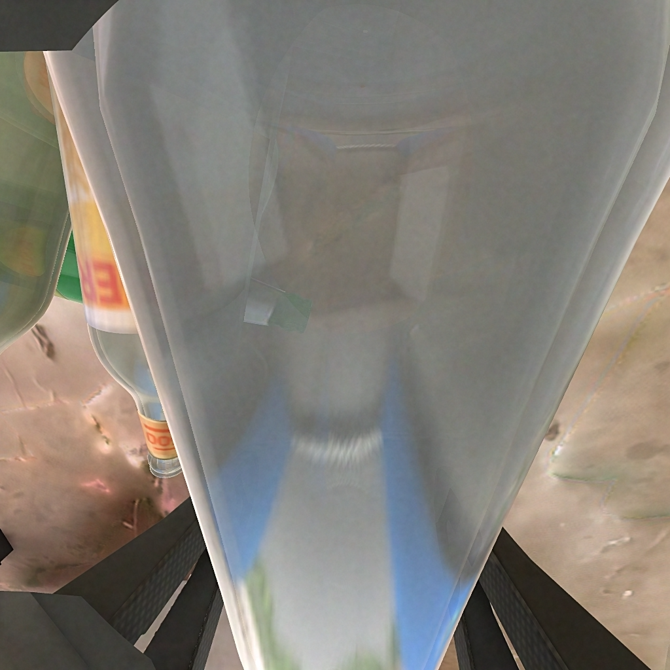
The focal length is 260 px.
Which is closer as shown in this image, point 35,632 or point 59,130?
point 35,632

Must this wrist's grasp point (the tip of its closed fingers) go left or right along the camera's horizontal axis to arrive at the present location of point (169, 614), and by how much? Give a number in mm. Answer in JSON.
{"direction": "left", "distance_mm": 47}

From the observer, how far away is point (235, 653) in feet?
0.92

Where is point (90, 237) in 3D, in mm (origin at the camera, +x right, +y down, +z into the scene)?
(-87, -35, 94)

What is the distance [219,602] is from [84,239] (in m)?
0.13

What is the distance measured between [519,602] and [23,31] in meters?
0.08

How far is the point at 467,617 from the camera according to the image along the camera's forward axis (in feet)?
0.23

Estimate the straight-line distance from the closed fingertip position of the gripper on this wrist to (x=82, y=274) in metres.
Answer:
0.13

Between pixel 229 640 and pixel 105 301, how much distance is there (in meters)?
0.40

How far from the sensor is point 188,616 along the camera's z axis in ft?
0.23

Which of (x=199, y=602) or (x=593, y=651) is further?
(x=199, y=602)

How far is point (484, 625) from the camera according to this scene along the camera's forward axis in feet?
0.22

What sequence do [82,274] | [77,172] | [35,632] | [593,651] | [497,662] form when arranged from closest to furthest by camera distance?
[35,632]
[593,651]
[497,662]
[77,172]
[82,274]

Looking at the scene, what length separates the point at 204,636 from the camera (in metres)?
0.07

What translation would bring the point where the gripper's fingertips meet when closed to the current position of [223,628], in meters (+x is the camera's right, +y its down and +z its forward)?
(-0.130, 0.285, 0.204)

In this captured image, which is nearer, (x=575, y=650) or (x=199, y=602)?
(x=575, y=650)

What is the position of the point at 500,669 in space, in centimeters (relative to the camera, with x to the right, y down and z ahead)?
(3.9, 7.9, 6.3)

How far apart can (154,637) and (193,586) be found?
0.038 feet

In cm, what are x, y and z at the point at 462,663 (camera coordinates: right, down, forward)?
(3.2, 8.4, 6.7)

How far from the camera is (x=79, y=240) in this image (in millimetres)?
98

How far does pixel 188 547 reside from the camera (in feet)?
0.19

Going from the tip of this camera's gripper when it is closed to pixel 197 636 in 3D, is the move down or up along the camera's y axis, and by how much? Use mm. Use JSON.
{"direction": "down", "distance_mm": 28}

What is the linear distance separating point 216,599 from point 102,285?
0.11 m

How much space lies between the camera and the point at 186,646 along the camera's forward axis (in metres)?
0.07

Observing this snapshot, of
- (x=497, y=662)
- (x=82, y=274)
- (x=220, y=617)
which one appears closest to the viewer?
(x=497, y=662)

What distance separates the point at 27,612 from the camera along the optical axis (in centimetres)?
1.0
